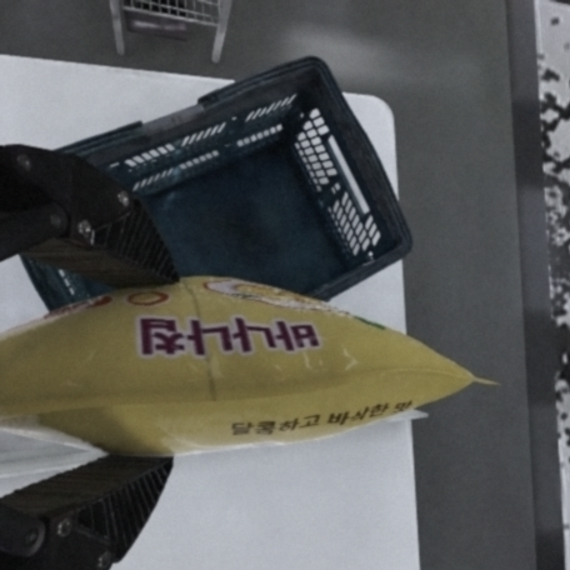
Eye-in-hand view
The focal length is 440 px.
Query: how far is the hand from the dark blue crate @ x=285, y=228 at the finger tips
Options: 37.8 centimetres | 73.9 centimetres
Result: 37.8 centimetres
